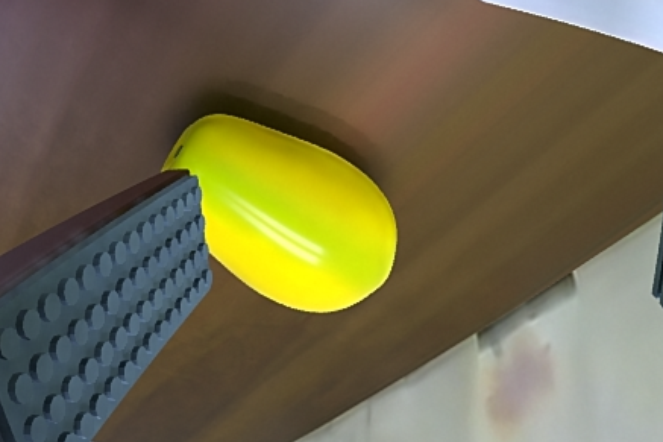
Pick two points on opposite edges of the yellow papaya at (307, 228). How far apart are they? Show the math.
Real size ≈ 10.1 cm
Endpoints: (166, 158), (390, 270)
Apparent size = √((390 − 166)² + (270 − 158)²) = 250 px
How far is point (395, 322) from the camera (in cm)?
38.2
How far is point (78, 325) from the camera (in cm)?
6.0
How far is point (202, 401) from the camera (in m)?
0.43
